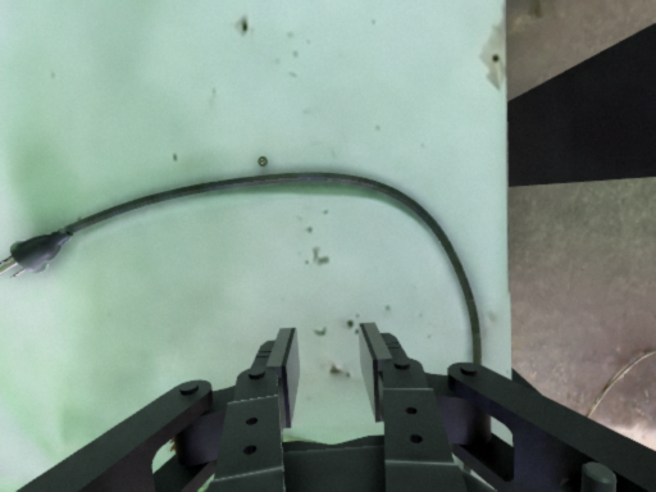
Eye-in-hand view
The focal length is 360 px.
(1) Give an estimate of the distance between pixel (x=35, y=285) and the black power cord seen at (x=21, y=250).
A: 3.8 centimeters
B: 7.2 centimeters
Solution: A
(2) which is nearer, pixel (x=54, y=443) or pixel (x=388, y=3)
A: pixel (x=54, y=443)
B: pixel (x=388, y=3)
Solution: B
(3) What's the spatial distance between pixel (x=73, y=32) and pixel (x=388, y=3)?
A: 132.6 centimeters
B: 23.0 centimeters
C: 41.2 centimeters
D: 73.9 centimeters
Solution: B
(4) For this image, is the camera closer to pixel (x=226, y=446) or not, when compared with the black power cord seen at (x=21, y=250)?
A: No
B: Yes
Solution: B
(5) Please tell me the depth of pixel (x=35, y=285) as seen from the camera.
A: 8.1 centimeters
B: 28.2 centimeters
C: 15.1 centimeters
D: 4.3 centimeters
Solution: B
